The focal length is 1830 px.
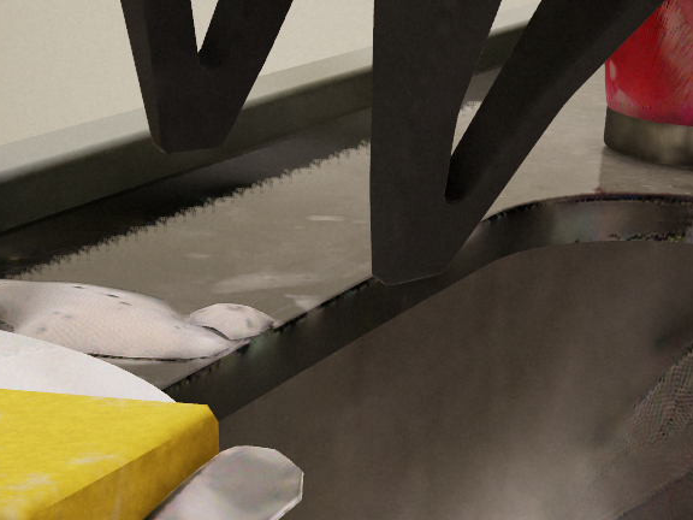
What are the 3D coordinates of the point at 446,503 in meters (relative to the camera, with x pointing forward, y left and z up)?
(0.717, -0.039, -0.095)

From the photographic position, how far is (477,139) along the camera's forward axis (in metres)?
0.277

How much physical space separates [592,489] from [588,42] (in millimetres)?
527

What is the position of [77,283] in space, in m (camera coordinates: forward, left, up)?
(0.564, 0.083, -0.007)

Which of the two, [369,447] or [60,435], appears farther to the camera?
[369,447]

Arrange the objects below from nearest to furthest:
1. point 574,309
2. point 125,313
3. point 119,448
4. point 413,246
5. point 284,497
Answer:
point 413,246 < point 119,448 < point 284,497 < point 125,313 < point 574,309

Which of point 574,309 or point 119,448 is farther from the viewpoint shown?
point 574,309

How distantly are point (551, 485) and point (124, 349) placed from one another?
309mm

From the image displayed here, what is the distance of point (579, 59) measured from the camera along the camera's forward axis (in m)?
0.272

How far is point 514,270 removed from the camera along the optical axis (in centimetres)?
73.6

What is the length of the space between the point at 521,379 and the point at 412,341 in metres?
0.104

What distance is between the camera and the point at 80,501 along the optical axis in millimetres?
315

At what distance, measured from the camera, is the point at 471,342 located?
717mm

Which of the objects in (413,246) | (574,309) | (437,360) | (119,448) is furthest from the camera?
(574,309)

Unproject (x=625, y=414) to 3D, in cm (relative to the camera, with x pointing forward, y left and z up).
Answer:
(77.7, -11.8, -6.5)

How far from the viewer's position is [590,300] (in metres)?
0.760

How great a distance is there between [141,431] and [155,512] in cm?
1.6

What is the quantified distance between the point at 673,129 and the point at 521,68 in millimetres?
529

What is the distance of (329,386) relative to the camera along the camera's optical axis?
60.2 cm

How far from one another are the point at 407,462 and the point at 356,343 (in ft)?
0.248

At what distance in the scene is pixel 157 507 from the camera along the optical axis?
0.341m

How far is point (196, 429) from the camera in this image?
14.02 inches

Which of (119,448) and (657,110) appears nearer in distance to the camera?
(119,448)
